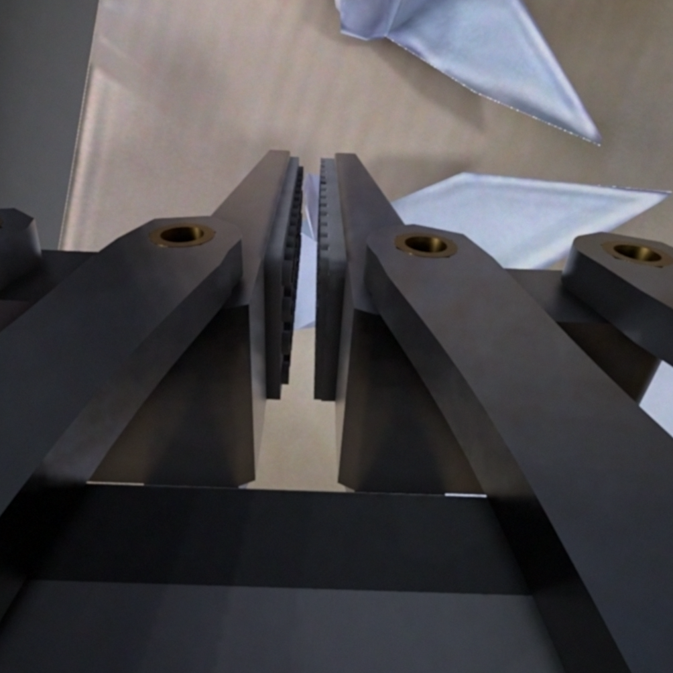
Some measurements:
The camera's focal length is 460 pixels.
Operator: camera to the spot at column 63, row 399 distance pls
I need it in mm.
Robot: 23 millimetres
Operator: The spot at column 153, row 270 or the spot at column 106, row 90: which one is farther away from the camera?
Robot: the spot at column 106, row 90
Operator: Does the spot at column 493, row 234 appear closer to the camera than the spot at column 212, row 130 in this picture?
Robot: yes
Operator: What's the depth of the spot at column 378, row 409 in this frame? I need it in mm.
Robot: 48 millimetres
